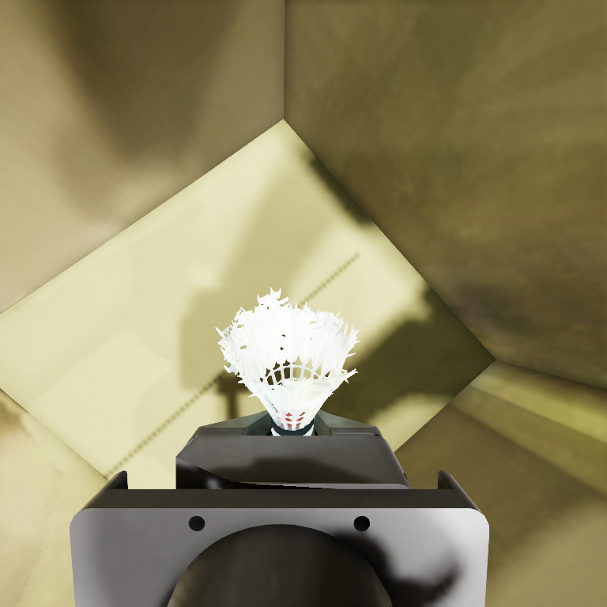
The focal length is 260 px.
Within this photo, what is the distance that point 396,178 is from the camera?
18.4cm

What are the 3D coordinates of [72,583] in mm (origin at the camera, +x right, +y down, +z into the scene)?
(-145, 175, 161)

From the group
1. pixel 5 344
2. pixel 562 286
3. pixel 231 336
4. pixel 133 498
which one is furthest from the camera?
pixel 5 344

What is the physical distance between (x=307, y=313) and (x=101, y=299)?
0.20 meters

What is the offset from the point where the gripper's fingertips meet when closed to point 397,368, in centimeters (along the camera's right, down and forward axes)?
(9.9, -1.0, 8.7)

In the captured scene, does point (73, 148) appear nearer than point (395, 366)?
Yes

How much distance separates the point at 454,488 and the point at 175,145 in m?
0.24

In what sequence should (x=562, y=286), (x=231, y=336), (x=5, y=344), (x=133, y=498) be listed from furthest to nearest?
(x=5, y=344) → (x=562, y=286) → (x=231, y=336) → (x=133, y=498)

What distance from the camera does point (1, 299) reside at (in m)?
0.21

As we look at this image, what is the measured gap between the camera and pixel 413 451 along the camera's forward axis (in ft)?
0.78

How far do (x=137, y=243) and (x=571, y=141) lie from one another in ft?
0.94

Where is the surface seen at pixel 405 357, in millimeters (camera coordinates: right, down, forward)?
(100, 53, 254)

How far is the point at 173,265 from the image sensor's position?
0.23 meters

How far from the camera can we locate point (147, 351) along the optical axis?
0.23 metres

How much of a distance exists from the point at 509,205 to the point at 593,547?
170mm

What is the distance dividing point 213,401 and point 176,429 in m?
0.04

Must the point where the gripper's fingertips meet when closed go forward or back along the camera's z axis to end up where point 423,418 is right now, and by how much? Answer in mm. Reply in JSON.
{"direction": "forward", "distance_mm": 89}

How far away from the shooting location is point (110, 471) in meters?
0.23

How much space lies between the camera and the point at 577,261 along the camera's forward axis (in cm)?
12.7

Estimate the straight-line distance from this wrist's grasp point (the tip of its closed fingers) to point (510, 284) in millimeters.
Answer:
168

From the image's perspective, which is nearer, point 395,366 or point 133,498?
point 133,498

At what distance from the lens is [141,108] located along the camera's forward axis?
0.491ft

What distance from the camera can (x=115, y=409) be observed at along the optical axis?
229 mm

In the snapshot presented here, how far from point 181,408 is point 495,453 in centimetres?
25.5

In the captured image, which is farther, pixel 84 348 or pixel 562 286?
pixel 84 348

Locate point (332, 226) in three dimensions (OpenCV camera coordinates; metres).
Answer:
(0.028, -0.074, 0.249)

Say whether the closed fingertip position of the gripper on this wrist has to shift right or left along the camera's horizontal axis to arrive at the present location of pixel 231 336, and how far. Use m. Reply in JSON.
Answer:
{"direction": "left", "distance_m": 0.027}
